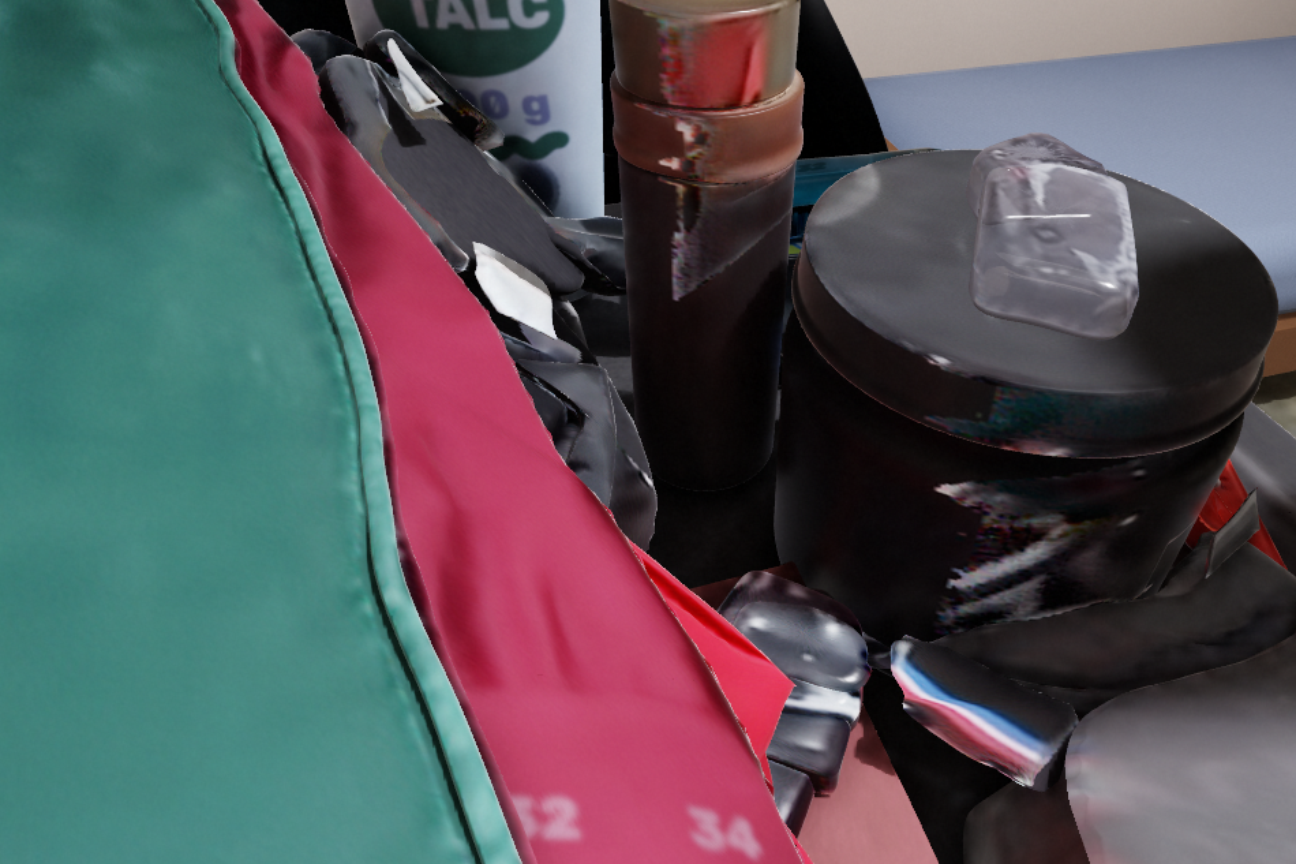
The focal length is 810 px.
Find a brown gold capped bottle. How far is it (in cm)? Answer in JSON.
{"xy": [716, 172], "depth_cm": 21.6}
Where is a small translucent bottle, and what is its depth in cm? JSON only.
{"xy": [1074, 273], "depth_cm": 16.8}
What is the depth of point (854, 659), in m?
0.202
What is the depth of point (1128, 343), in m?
0.174
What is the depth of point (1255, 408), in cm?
34.5
